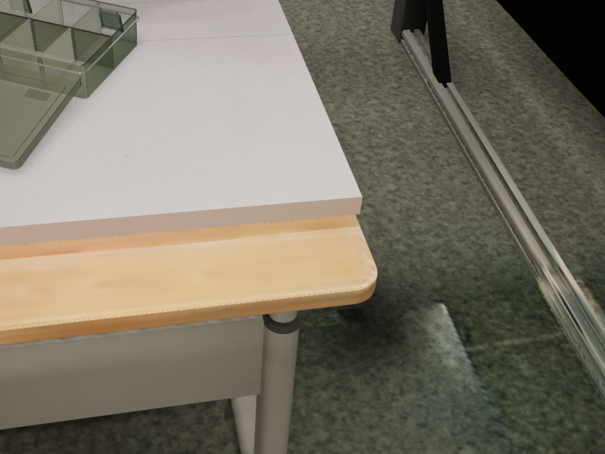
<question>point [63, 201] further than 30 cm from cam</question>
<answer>Yes.</answer>
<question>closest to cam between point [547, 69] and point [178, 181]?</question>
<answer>Point [178, 181] sits closer.</answer>
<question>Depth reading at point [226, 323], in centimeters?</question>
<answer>Roughly 94.4 cm from the viewpoint.</answer>
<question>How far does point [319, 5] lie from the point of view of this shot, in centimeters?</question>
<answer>Approximately 236.4 cm.</answer>
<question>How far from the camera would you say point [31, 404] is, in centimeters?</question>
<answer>Close to 96.3 cm.</answer>
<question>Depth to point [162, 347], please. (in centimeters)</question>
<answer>About 94.8 cm from the camera.</answer>
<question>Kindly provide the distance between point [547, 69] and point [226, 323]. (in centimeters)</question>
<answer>Estimated: 152.6 cm.</answer>
